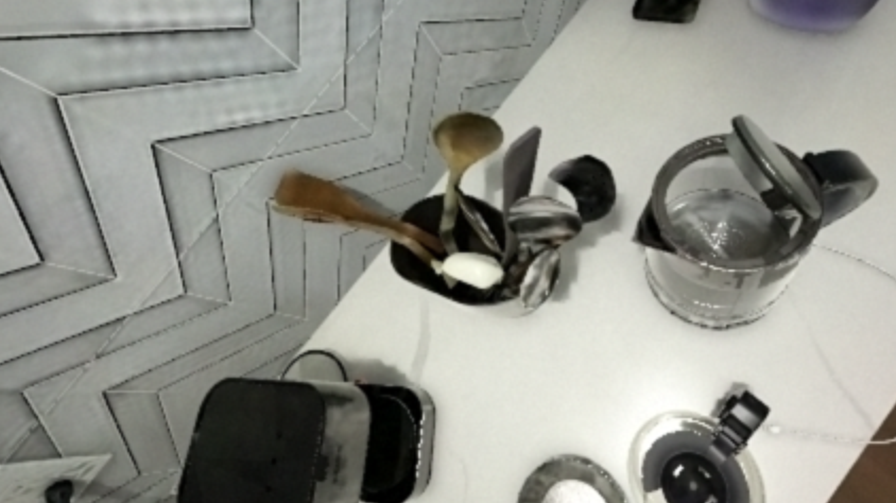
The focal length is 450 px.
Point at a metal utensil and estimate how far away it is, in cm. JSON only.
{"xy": [542, 287], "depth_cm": 45.4}
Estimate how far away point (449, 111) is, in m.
0.717
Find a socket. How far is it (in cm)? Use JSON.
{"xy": [20, 478], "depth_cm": 51.8}
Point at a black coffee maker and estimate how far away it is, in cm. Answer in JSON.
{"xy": [336, 440], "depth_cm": 43.9}
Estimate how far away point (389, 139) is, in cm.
65.7
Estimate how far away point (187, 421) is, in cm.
66.7
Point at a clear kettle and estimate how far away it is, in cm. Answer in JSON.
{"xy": [731, 245], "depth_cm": 50.9}
